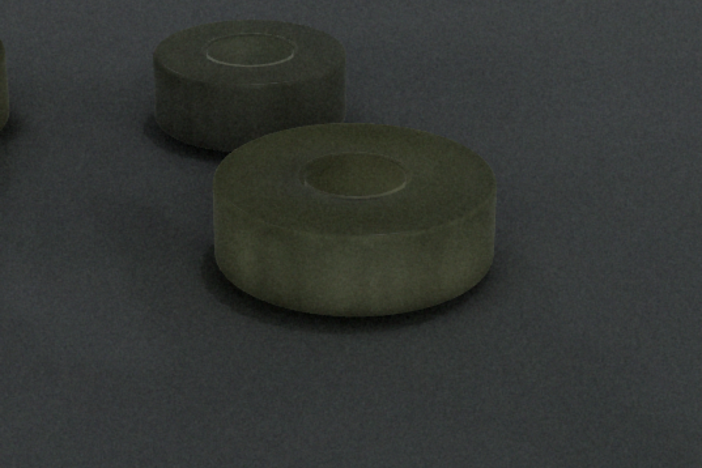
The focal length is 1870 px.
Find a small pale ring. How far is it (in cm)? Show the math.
Location: (262, 88)
Edge pixels: (154, 85), (346, 85)
Apparent size = 346 - 154 = 192 px
True size ~ 4.6 cm
Depth = focal length * true size / apparent size = 1870 * 4.6 / 192 = 44.8 cm
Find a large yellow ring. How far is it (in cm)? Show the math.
Location: (319, 237)
Edge pixels: (213, 219), (495, 219)
Apparent size = 495 - 213 = 282 px
True size ~ 5.7 cm
Depth = focal length * true size / apparent size = 1870 * 5.7 / 282 = 37.8 cm
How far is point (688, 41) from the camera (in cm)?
52.7
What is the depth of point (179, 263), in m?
0.39
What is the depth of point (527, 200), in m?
0.43
